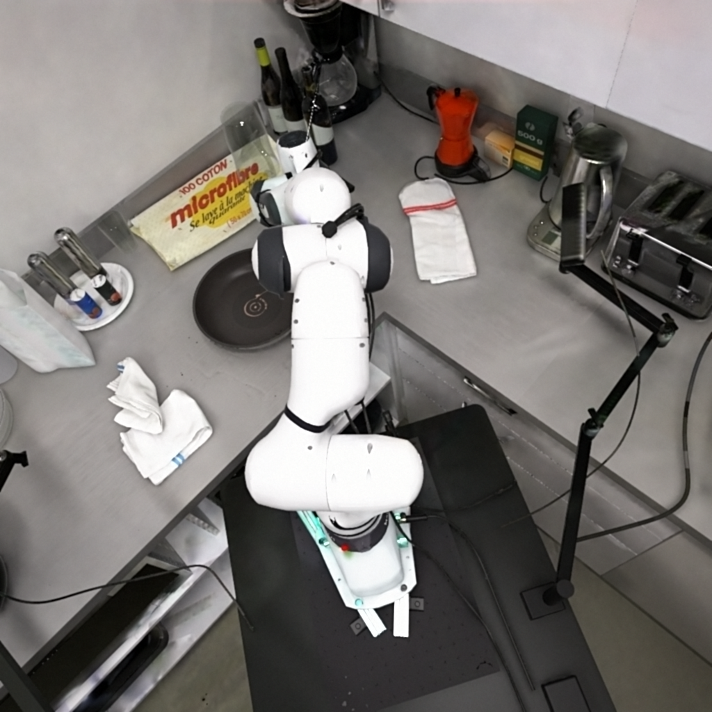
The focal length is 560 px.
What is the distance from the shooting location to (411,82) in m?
1.710

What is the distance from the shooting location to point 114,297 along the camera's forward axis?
1.526 metres

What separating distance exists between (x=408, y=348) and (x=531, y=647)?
81.4 cm

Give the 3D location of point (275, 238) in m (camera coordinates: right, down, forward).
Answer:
(-0.119, -0.174, 0.823)

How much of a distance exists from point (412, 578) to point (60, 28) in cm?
139.8

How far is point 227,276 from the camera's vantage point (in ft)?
5.008

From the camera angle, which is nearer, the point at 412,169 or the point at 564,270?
the point at 564,270

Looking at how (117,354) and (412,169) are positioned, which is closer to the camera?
(117,354)

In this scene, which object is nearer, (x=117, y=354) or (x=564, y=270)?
(x=564, y=270)

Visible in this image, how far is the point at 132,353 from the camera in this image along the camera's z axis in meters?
1.464

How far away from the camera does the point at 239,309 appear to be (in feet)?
4.863

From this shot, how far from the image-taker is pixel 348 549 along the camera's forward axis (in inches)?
38.03

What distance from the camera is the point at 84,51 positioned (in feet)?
4.316

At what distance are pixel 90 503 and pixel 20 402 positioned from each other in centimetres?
37.3

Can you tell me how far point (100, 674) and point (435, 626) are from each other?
3.329 ft

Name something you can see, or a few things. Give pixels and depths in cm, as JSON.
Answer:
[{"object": "yellow printed cloth", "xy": [178, 242], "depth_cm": 162.3}, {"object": "grinder", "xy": [85, 263], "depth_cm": 148.0}, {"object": "red moka pot", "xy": [455, 99], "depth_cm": 142.5}]

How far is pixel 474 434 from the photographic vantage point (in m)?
1.199

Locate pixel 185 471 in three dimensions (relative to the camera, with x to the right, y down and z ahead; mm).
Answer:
(-392, 265, 1284)
